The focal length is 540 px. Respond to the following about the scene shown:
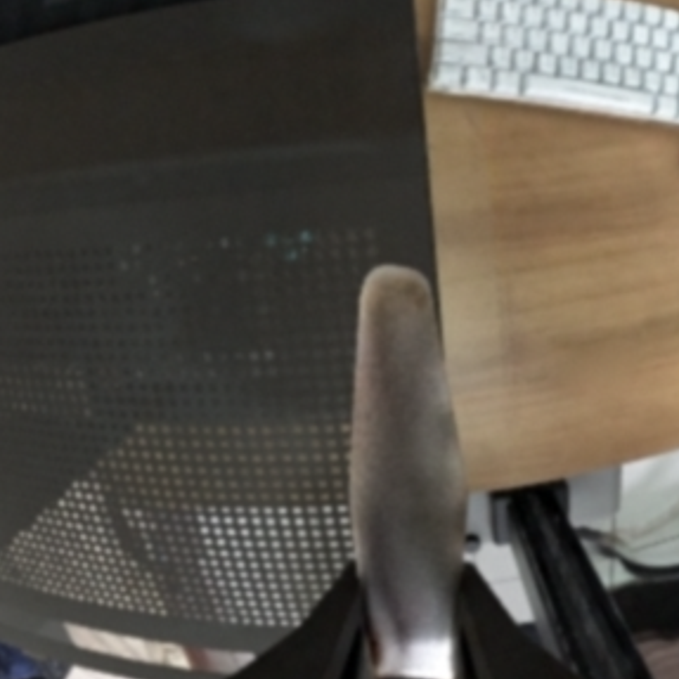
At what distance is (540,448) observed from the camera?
18.93 inches

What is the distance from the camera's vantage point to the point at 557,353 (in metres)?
0.455

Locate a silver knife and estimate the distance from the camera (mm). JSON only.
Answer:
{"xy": [427, 538], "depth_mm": 100}

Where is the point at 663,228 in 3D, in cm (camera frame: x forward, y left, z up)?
(41.5, -28.7, 8.7)

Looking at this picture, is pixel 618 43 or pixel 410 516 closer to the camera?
pixel 410 516

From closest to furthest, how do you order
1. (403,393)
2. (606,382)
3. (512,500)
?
(403,393) < (606,382) < (512,500)

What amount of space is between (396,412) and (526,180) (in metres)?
0.385

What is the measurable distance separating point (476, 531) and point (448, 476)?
1.151 metres

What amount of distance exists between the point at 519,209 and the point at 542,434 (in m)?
0.209

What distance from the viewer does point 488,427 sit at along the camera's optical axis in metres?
0.479

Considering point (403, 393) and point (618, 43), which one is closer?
point (403, 393)

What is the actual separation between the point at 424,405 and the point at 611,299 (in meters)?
0.415

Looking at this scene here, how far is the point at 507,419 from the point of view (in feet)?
1.561

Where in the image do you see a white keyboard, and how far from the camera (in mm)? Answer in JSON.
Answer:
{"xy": [479, 20], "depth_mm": 365}

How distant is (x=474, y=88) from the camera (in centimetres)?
38.6

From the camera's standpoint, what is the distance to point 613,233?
1.381 ft

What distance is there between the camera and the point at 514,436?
480 mm

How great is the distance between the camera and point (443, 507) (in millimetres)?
97

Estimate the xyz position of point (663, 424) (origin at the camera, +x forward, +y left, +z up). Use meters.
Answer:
(0.465, -0.308, -0.100)
